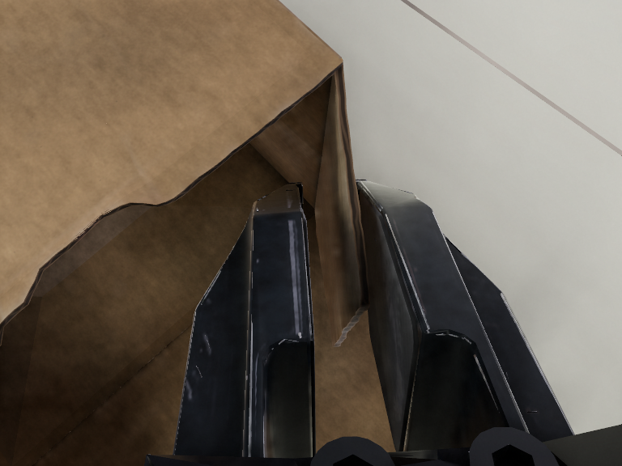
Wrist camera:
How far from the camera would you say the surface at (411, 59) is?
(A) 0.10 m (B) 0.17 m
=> (B) 0.17 m
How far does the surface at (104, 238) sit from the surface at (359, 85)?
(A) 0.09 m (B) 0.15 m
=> (A) 0.09 m
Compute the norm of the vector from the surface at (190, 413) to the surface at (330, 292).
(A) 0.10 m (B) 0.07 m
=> (B) 0.07 m
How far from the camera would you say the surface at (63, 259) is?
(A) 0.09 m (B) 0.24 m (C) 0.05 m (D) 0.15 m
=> (D) 0.15 m
